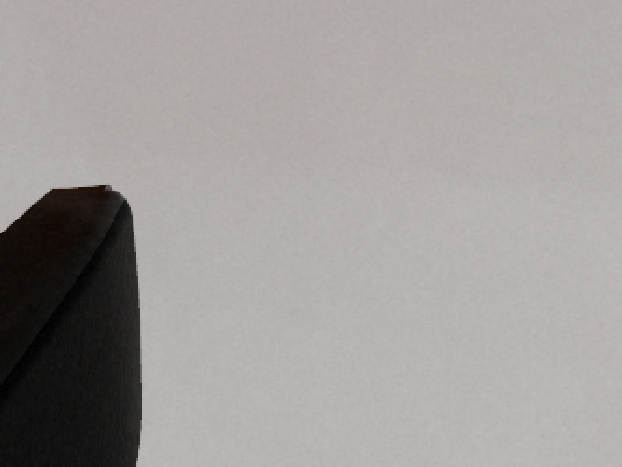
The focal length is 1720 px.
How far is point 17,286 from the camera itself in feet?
0.333

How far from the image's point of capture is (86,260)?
0.106m

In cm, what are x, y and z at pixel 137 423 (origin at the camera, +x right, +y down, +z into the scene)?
(-1.2, 1.3, 12.3)

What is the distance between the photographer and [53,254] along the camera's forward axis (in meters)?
0.105

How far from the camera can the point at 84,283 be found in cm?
10.5

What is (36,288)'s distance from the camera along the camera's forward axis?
0.101 metres

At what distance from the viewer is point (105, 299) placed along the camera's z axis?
0.110m

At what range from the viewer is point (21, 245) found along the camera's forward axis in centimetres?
10.7

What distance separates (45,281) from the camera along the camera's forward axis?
0.102 metres

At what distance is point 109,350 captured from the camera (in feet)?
0.368
